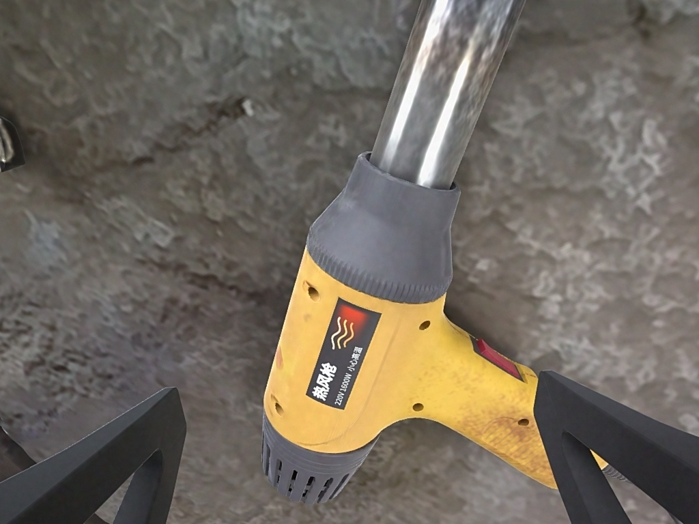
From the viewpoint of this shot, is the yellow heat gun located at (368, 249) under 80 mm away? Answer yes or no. No.
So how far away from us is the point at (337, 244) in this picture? About 161 mm.
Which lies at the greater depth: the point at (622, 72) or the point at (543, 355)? The point at (543, 355).
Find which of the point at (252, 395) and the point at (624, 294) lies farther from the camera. The point at (252, 395).
